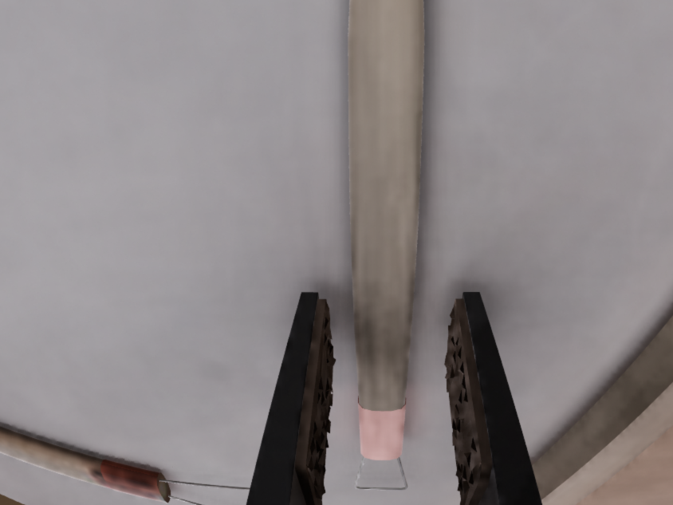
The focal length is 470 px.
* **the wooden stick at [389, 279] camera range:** 10.6 centimeters
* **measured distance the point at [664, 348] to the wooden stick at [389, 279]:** 8.8 centimeters
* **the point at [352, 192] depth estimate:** 9.5 centimeters
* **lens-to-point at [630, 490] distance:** 18.8 centimeters
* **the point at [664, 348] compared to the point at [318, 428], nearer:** the point at [318, 428]
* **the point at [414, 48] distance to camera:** 7.6 centimeters
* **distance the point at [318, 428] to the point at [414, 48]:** 7.4 centimeters
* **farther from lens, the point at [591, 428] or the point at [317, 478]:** the point at [591, 428]
